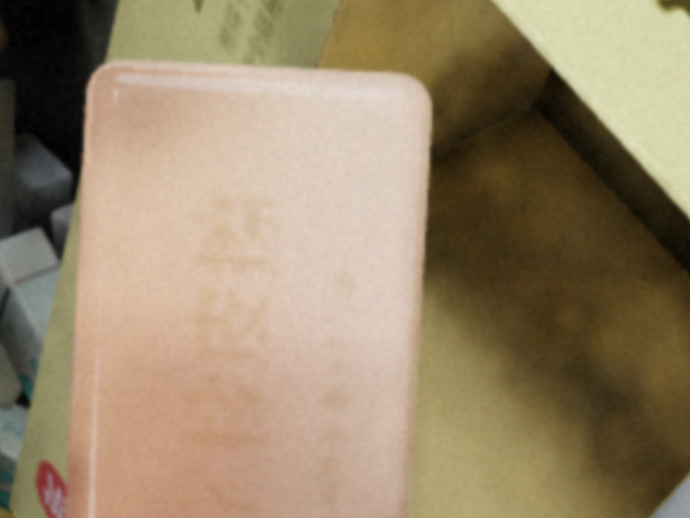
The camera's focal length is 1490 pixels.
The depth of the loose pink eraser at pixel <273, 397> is 4.2 inches.
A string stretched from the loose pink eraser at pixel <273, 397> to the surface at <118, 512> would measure 0.5 inches.
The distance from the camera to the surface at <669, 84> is 5.0 inches.
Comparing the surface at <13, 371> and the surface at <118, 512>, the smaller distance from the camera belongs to the surface at <118, 512>.
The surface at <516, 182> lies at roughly 7.4 inches from the camera.
